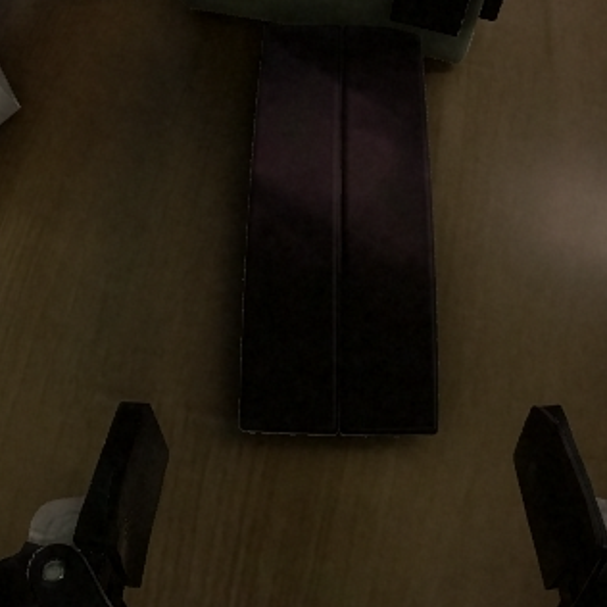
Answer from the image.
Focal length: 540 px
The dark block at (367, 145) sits 18.4 centimeters from the camera.
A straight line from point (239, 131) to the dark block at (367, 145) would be 5.5 centimeters long.
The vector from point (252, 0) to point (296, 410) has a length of 16.4 centimeters.
